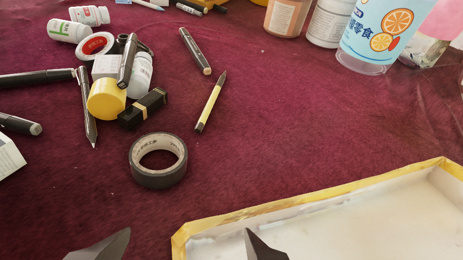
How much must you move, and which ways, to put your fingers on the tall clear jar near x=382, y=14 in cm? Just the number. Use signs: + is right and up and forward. (26.8, 19.9, 27.2)
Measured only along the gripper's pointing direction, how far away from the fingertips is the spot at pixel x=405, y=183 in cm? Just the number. 14.5
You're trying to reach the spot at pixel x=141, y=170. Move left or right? left
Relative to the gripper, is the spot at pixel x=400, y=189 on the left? no
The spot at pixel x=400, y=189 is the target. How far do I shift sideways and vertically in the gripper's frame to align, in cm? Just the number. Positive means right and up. (21.3, -2.8)
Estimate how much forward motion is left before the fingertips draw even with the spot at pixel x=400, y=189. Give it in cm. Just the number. 14.0
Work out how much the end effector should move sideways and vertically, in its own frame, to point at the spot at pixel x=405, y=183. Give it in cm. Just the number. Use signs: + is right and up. (22.3, -2.4)
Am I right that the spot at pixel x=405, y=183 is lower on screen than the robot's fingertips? no
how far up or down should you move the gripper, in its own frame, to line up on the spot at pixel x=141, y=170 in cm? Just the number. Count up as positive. 0.3
